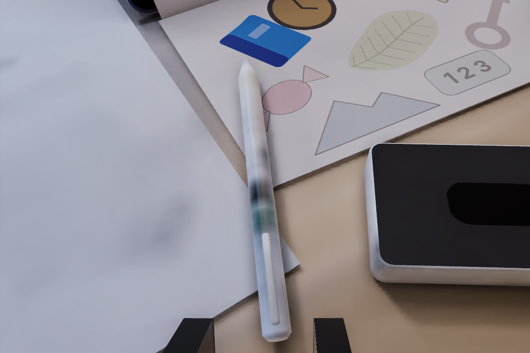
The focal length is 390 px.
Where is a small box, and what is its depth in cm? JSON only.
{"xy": [413, 240], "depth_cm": 14.9}
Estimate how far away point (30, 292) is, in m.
0.155
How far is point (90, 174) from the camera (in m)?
0.183
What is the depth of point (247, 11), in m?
0.244
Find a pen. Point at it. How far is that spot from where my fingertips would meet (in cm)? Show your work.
Where the fingertips would meet: pixel (263, 350), depth ~ 10.5 cm
Pen: pixel (254, 130), depth ~ 18.2 cm
Forward = object depth - fingertip depth = 18.2 - 10.5 = 7.7 cm
Right of the fingertips ~ -1.1 cm
Down from the fingertips ~ -7.5 cm
Total distance = sqrt(forward**2 + right**2 + down**2) = sqrt(7.7**2 + (-1.1)**2 + (-7.5)**2) = 10.8 cm
